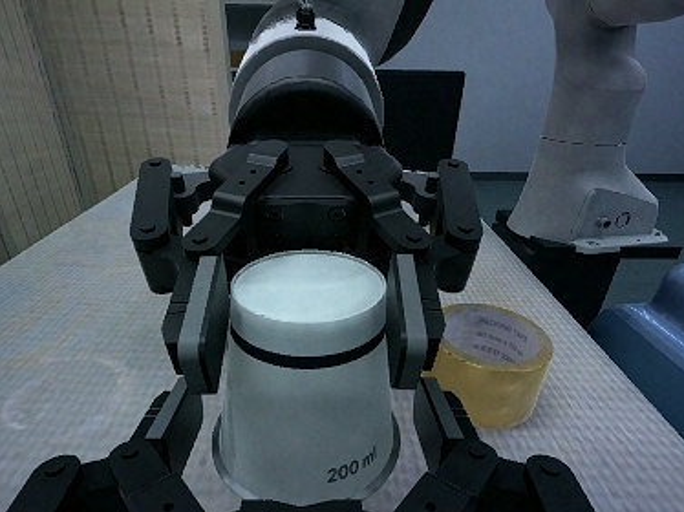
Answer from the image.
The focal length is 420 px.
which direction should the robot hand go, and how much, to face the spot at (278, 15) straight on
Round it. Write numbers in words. Two centimetres to the left, then seventeen centimetres up.
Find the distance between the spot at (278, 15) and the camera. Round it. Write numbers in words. Twenty-seven centimetres.
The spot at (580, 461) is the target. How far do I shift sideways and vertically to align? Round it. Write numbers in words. Nineteen centimetres to the right, then twelve centimetres down.
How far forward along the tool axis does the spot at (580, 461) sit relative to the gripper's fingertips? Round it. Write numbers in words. Eight centimetres.
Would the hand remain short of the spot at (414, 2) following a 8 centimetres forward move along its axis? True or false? True.
